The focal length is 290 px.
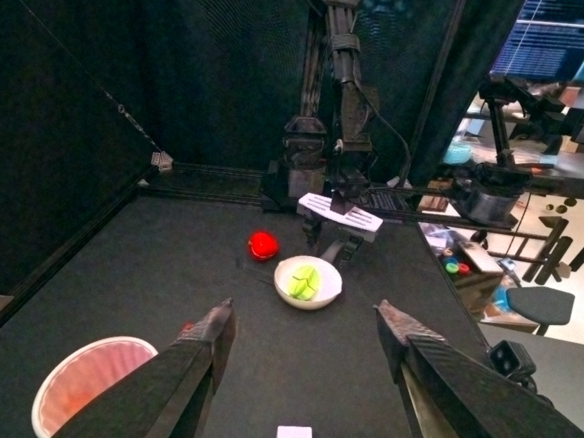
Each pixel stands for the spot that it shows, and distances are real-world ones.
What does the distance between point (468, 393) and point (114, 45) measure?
0.867 meters

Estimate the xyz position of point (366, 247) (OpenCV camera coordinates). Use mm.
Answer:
(171, 67, 655)

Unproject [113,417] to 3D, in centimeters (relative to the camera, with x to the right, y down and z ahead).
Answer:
(-4.0, 4.5, 6.3)

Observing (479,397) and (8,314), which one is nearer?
(479,397)

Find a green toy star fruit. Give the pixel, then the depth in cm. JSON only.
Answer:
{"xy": [299, 288], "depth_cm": 47.2}

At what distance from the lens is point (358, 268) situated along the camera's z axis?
58.9 centimetres

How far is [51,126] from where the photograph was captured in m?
0.517

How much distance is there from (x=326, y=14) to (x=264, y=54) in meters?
0.349

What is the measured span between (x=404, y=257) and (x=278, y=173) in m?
0.360

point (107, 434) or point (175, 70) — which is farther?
point (175, 70)

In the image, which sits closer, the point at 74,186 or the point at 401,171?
the point at 74,186

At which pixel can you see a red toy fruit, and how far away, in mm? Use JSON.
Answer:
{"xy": [258, 244], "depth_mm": 555}

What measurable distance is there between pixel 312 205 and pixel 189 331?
43.5cm

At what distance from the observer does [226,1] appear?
71.2 cm

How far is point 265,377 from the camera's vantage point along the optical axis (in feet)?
1.248

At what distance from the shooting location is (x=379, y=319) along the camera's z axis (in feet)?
0.380

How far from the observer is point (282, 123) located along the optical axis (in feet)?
2.946

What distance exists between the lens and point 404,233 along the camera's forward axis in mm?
722

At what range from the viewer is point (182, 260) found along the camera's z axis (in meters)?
0.564
